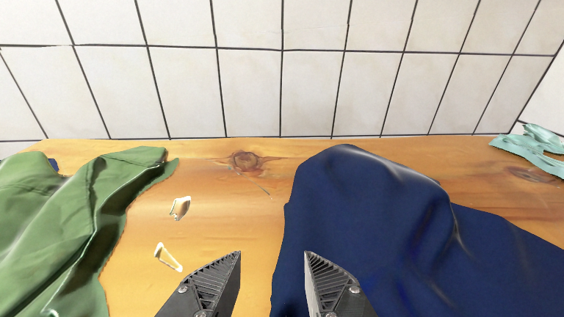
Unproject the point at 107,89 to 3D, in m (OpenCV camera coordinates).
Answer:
(-0.602, -0.239, 0.763)

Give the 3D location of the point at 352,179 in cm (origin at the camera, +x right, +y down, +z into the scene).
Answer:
(11.0, 3.3, 34.4)

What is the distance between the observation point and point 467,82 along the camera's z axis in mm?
866

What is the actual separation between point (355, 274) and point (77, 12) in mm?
973

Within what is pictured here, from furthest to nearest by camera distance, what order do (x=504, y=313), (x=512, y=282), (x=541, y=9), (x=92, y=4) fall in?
(x=541, y=9), (x=92, y=4), (x=512, y=282), (x=504, y=313)

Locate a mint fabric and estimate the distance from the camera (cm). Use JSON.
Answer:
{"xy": [542, 138], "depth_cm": 56.9}

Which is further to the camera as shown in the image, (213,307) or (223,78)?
(223,78)

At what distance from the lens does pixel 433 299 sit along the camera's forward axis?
215 millimetres

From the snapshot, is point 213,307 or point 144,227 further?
point 144,227

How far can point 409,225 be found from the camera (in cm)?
26.7

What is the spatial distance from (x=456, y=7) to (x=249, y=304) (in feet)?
3.371

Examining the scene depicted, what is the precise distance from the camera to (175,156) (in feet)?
1.574

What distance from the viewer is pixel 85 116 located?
802 mm

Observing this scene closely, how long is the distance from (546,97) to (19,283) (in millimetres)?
1490

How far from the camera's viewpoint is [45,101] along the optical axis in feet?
2.512

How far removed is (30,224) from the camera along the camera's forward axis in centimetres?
25.5

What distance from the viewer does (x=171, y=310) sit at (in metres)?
0.096

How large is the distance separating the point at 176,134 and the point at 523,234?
37.46 inches
